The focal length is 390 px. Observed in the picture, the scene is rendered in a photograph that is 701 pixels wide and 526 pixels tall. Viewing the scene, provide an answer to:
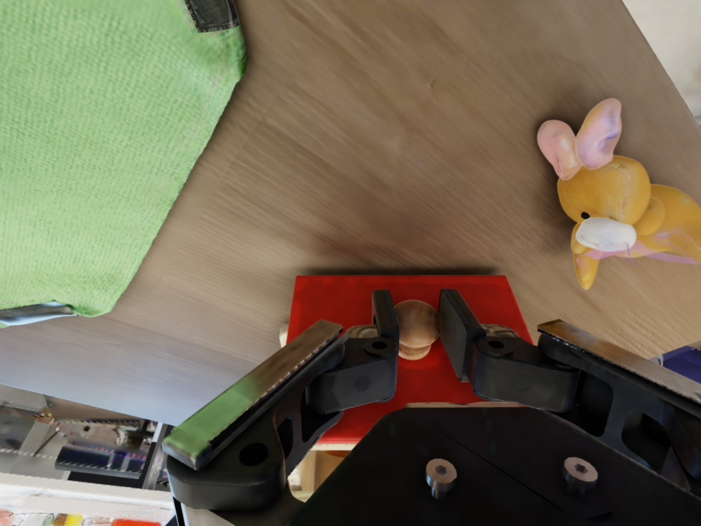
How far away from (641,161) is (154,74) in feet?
0.65

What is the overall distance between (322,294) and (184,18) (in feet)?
0.42

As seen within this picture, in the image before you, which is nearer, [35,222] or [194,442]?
[194,442]

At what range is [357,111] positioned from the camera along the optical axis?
0.493 feet

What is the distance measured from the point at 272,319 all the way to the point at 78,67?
164 millimetres

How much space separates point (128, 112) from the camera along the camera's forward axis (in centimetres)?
14.8

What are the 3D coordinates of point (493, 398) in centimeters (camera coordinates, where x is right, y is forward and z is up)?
(4.6, 12.6, -4.4)

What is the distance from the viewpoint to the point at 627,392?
0.330 feet

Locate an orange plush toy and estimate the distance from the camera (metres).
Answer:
(615, 224), 0.149 metres

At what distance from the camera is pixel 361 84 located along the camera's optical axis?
0.469ft

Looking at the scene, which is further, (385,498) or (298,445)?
(298,445)

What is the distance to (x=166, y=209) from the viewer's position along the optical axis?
181mm

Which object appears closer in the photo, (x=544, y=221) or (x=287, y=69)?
(x=287, y=69)

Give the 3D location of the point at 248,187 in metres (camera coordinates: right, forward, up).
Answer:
(-0.047, 0.177, 0.034)

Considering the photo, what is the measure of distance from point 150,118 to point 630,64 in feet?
0.58

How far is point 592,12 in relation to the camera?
0.13 meters

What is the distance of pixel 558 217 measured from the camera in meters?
0.19

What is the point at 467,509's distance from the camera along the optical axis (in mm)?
69
